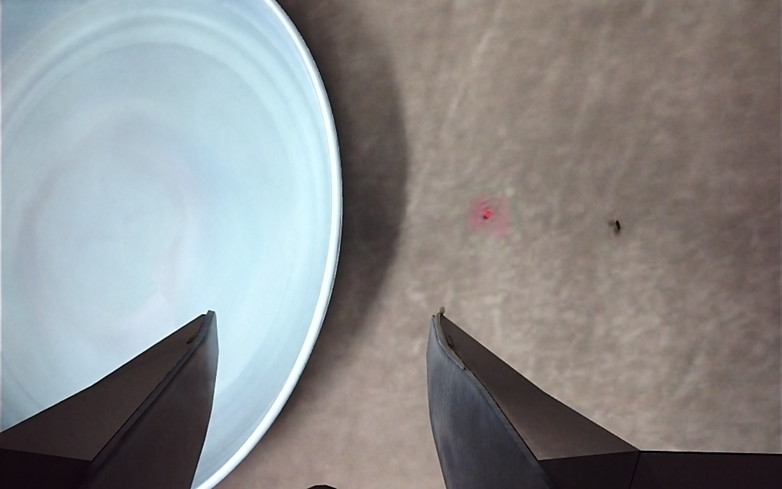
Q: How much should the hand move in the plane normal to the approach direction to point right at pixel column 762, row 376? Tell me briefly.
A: The gripper should go 108 mm right and 27 mm down.
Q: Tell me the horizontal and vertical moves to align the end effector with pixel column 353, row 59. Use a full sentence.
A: Centering the claw on pixel column 353, row 59 means moving it 9 mm right and 38 mm up.
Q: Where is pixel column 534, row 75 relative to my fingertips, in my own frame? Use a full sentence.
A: I can touch pixel column 534, row 75 with my fingertips by moving 62 mm right, 37 mm up and 80 mm forward.
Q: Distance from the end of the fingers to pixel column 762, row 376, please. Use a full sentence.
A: From the fingertips, the distance to pixel column 762, row 376 comes to 112 mm.
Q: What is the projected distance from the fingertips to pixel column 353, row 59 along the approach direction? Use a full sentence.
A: Pixel column 353, row 59 lies ahead of the gripper tips, along the gripper axis, by 110 mm.
